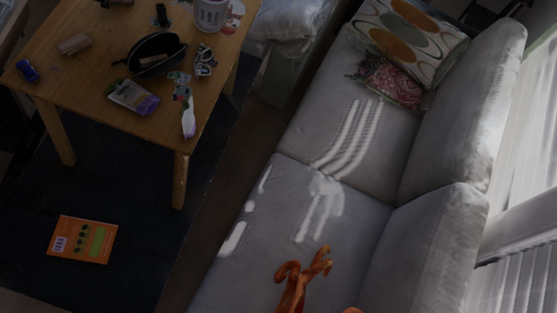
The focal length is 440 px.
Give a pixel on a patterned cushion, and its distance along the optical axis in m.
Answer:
(380, 22), 2.005 m

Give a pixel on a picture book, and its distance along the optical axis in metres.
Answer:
(82,242), 1.478 metres

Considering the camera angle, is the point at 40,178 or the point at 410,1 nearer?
the point at 40,178

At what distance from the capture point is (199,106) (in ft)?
3.903

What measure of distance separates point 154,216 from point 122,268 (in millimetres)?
202

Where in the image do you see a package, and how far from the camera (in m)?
(149, 103), 1.128 m

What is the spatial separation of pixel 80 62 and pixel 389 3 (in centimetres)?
139.4

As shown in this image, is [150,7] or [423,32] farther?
[423,32]

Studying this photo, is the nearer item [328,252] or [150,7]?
[150,7]

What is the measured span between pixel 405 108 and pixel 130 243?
1285 millimetres

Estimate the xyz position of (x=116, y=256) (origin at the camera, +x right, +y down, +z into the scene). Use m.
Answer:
(-0.543, 0.336, 1.490)

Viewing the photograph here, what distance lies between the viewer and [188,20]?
1.305 meters

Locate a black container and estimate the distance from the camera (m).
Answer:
(156,47), 1.214 m

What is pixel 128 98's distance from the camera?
1.128 m

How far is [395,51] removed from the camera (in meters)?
2.005

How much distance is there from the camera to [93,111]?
1117mm

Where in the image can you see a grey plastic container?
[205,19]

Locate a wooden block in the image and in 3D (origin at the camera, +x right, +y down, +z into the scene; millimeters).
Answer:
(72, 43), at (-533, -292, 1153)

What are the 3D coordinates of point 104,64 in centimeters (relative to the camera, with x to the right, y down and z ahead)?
(-46.2, -24.6, 118.2)

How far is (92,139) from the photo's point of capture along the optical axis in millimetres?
1646

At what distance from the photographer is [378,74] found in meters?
2.021

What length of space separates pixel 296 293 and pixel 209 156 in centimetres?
63.0

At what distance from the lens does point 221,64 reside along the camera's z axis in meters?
1.263
